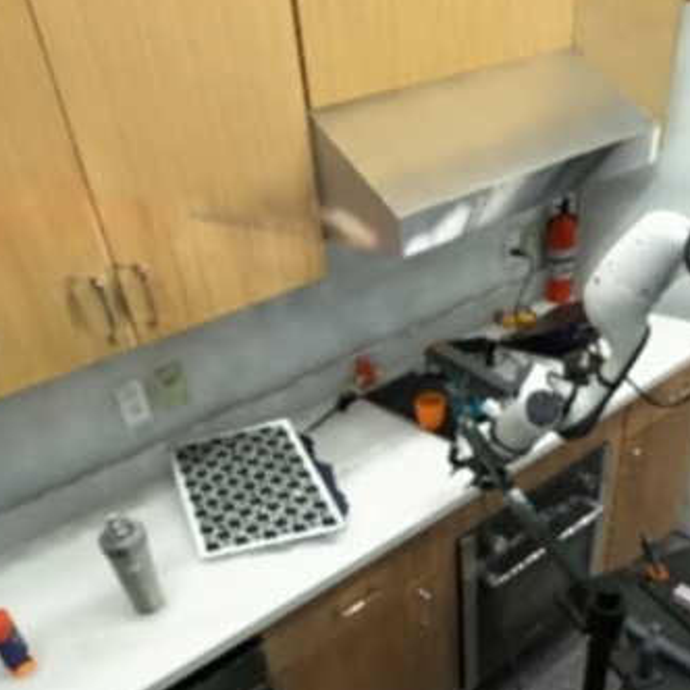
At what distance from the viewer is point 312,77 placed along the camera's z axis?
1.273 metres

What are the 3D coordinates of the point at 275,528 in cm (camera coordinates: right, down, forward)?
(-16.1, 41.9, 132.5)

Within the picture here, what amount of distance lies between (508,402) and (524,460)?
0.540 metres

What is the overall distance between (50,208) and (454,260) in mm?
1368

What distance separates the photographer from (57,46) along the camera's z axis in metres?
0.998

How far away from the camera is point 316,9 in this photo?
1250 millimetres

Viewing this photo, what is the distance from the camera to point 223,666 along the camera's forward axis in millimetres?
1103

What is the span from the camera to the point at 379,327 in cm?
200.5

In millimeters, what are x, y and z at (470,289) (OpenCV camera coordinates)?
(402, -142, 2220)

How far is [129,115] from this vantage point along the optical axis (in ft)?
3.543

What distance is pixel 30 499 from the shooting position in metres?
1.429

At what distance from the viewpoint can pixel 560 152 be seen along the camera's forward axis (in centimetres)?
141.1

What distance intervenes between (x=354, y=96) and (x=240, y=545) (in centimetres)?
93.0

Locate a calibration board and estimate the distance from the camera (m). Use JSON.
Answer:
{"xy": [246, 501], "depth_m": 1.404}

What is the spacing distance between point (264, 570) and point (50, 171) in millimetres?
827
